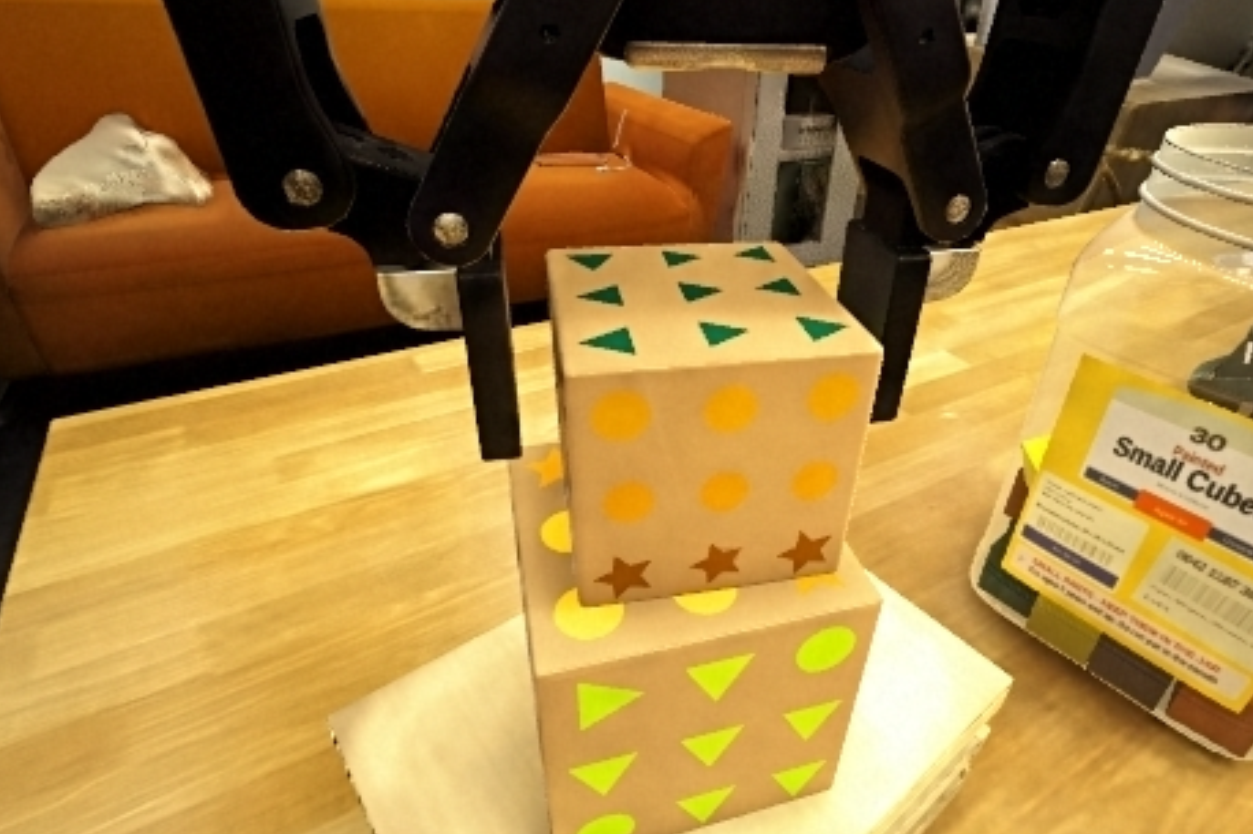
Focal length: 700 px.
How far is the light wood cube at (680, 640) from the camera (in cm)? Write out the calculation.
Actual size ~ 6.9 cm
Opposite edges: (528, 659), (878, 617)
Apparent size = sqrt((878 - 528)**2 + (659 - 617)**2) = 353 px
Depth = focal length * actual size / apparent size = 700 * 6.9 / 353 = 13.7 cm
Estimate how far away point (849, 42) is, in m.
0.103
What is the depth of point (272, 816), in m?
0.221
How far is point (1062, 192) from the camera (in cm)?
12.2
